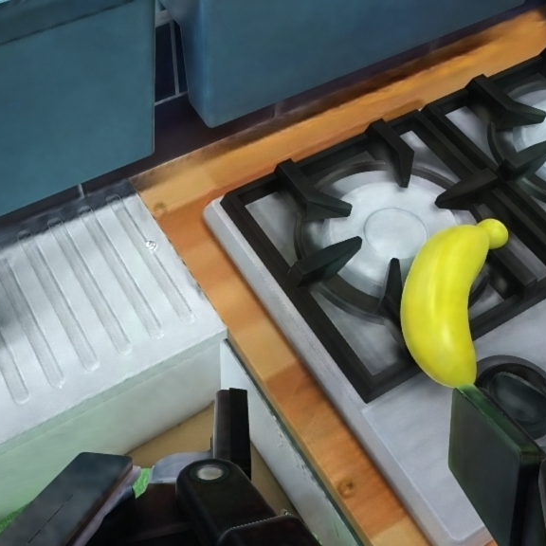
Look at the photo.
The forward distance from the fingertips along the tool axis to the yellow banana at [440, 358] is 0.117 m.
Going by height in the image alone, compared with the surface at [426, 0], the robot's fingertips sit lower.
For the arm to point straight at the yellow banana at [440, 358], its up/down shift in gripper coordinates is 0.030 m down.
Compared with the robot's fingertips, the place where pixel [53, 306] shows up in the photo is higher.
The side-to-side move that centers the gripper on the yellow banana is 0.061 m to the right.
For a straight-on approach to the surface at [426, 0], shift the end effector 0.083 m to the right and 0.132 m up.
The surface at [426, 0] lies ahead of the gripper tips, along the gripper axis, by 0.250 m.
